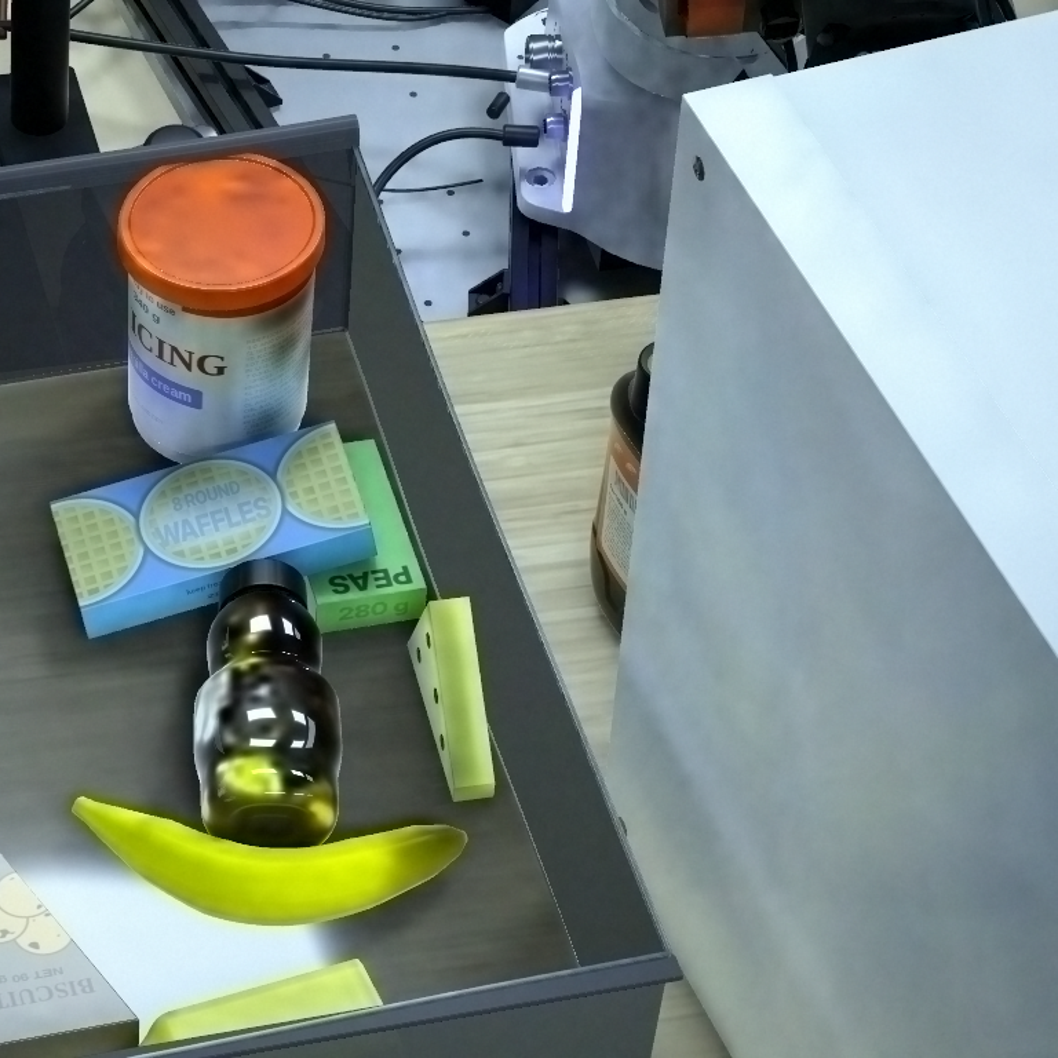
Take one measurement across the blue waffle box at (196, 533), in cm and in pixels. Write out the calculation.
True span ≈ 13.2 cm
Endpoints: (69, 570), (357, 487)
Apparent span = √((357 - 69)² + (570 - 487)²) = 300 px
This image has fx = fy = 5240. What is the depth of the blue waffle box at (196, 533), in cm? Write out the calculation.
Distance = focal length · true span / apparent span = 5240 · 13.2 / 300 = 230.6 cm
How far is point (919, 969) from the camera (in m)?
1.935
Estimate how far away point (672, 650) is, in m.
2.101
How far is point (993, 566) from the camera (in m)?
1.783
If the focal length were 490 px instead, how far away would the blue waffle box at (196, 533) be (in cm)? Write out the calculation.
Distance = focal length · true span / apparent span = 490 · 13.2 / 300 = 21.6 cm
